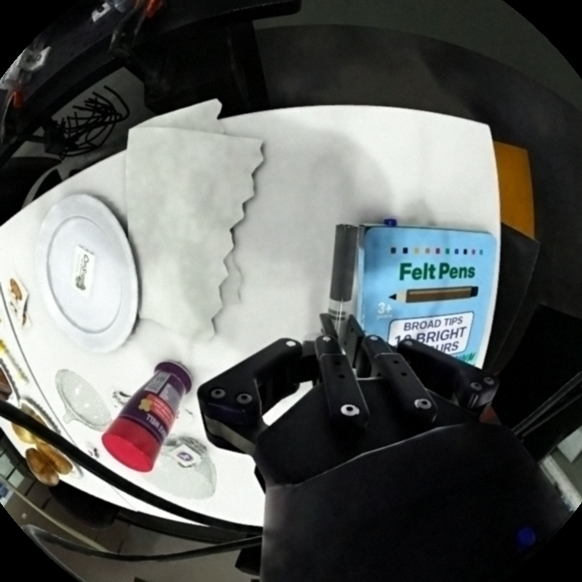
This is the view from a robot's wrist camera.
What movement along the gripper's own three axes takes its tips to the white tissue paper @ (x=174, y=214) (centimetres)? 13.6 cm left; 8.2 cm up; 5.6 cm forward
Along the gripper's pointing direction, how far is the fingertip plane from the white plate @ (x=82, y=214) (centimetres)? approximately 5.1 cm
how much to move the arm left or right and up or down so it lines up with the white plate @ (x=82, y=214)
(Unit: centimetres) 25.4 cm left; 9.6 cm up
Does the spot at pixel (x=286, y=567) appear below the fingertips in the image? yes
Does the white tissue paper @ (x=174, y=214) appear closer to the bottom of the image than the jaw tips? no
